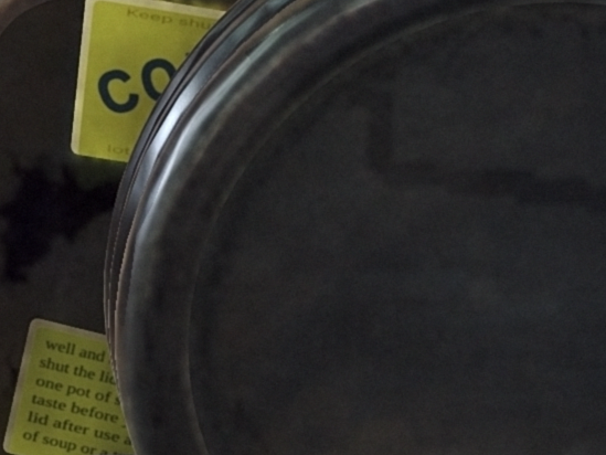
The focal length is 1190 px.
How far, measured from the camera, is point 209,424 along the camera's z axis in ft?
0.40

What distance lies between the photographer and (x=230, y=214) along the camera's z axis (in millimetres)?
116

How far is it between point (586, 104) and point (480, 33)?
12mm

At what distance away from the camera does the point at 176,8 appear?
0.17m

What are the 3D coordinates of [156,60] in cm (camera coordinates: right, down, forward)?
(-2.1, -2.3, 17.0)

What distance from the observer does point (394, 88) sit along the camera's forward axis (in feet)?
0.37

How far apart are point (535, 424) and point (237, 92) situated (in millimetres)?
47

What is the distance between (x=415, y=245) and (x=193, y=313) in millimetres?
23

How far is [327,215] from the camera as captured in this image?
0.12 m

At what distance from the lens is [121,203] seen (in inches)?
4.96

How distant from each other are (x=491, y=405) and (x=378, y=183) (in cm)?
2.7

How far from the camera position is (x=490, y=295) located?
0.12 meters

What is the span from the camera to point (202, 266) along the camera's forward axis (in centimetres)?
11.7

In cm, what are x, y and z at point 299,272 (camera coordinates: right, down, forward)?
(0.0, 0.4, 11.9)

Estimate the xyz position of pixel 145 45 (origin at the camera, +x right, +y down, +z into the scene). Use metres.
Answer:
(-0.022, -0.025, 0.169)

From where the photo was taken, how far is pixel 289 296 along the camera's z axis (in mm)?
119
